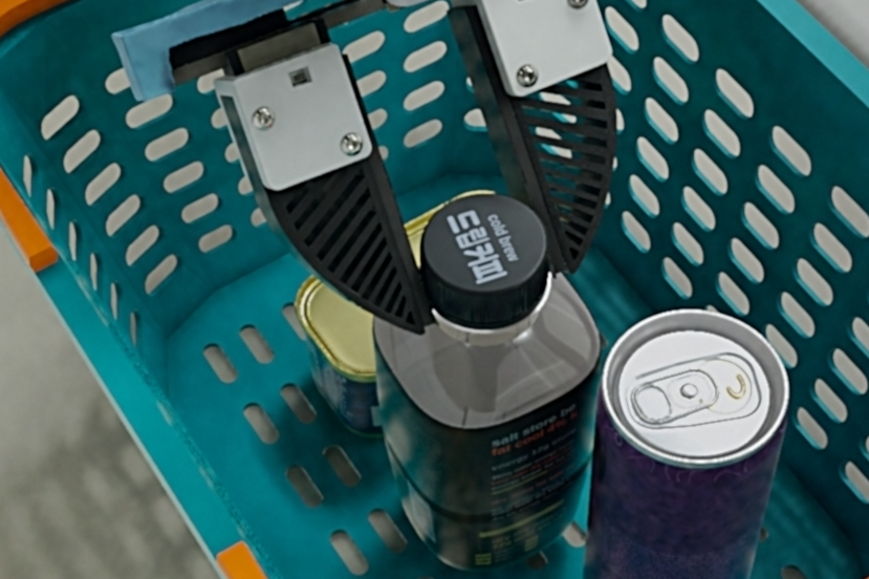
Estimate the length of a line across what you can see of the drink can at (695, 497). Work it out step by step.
Real size: about 5.5 cm
Opposite edges: (591, 473), (765, 514)
Apparent size = sqrt((765 - 591)^2 + (514 - 473)^2) = 179 px
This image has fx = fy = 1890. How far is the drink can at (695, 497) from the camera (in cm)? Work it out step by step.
Depth = focal length * real size / apparent size = 1890 * 5.5 / 179 = 58.1 cm
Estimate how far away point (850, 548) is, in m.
0.69
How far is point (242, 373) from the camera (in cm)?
76.0
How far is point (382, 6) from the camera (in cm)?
56.6
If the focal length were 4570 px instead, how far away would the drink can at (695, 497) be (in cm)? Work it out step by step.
Depth = focal length * real size / apparent size = 4570 * 5.5 / 179 = 140.4 cm
